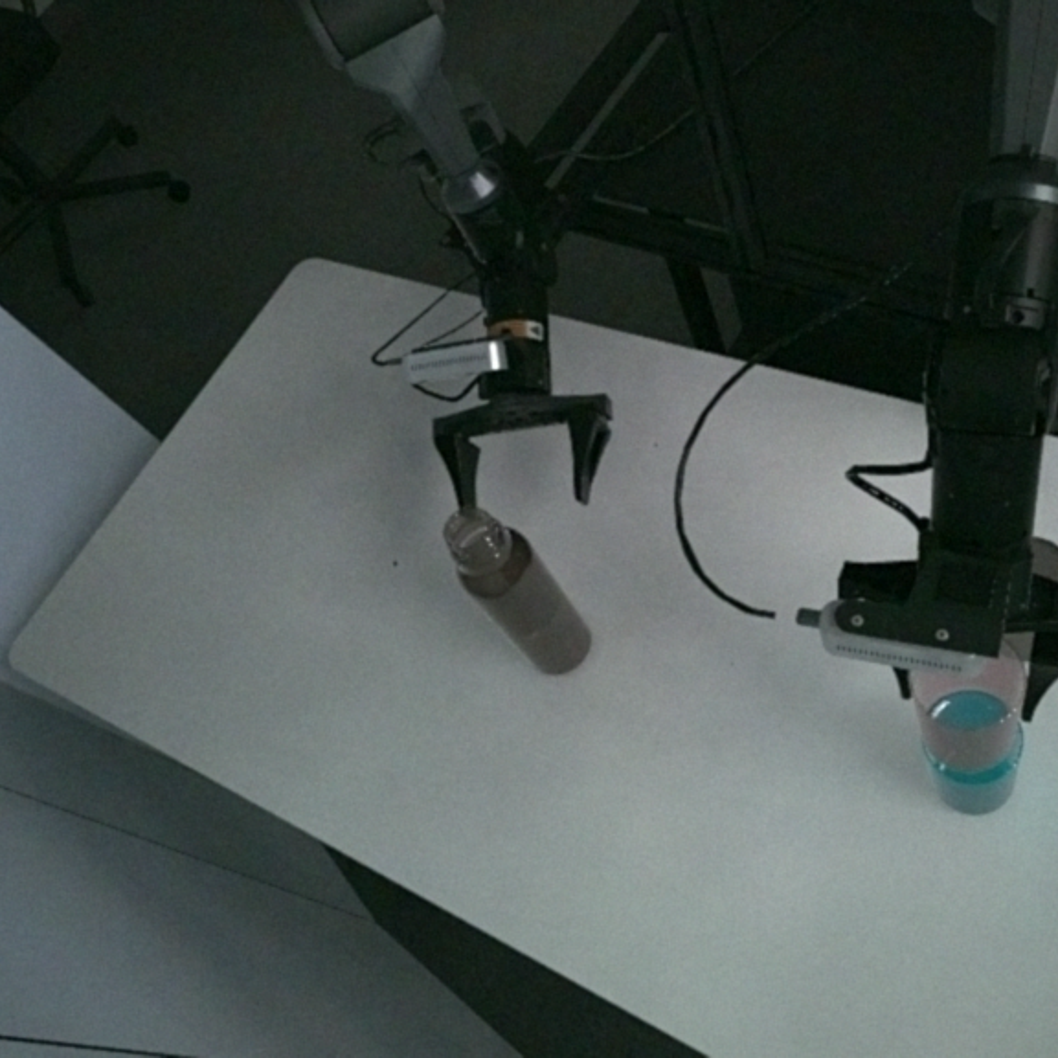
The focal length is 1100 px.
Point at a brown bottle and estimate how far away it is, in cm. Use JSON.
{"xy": [474, 533], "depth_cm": 88.9}
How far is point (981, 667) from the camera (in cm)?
58.5
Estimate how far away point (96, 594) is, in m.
1.209
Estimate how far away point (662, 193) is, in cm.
123.4
